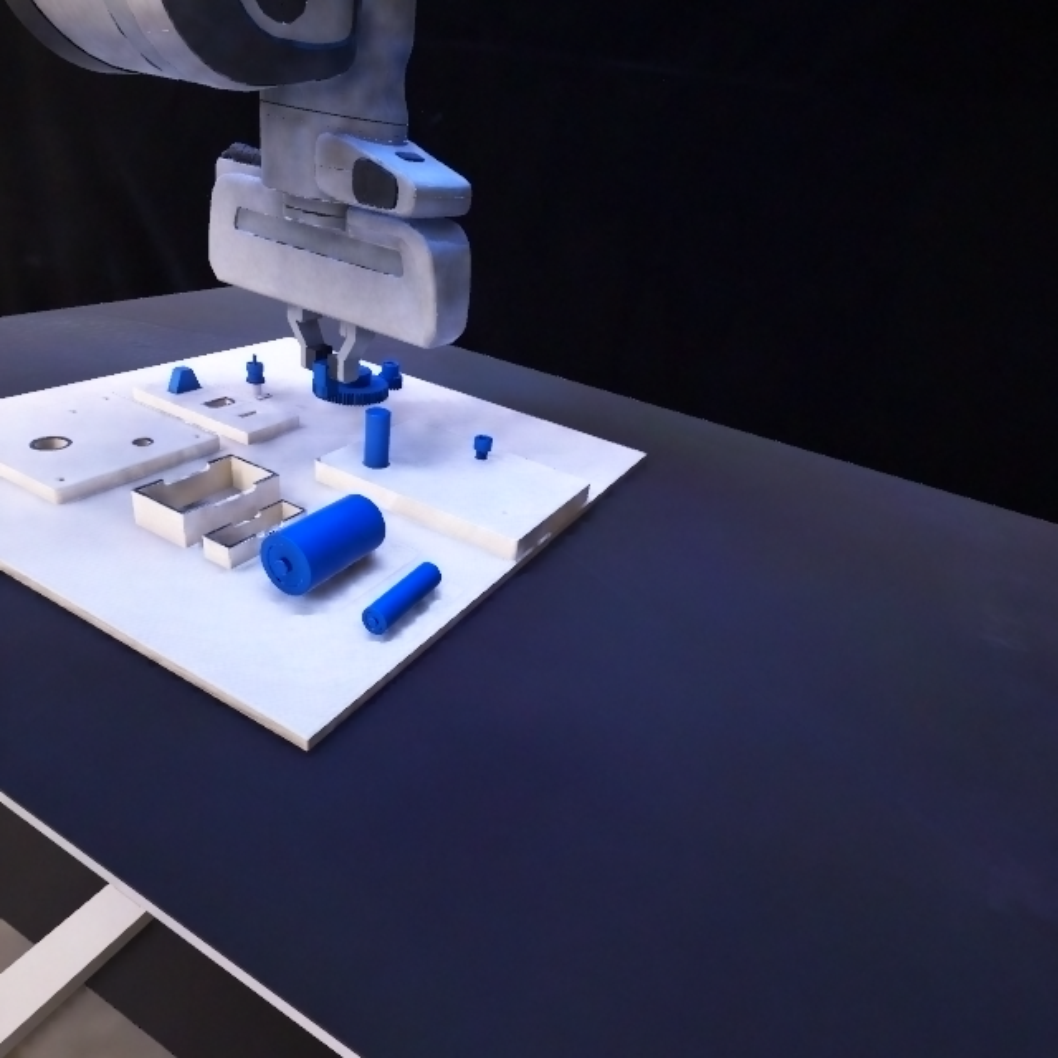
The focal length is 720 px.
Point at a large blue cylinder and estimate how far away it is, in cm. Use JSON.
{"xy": [296, 571], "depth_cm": 34.6}
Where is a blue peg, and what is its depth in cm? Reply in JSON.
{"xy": [381, 432], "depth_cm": 44.9}
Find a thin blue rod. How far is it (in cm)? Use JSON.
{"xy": [376, 619], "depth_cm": 33.4}
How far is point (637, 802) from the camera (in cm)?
28.2
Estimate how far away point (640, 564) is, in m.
0.441
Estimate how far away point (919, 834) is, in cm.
28.8
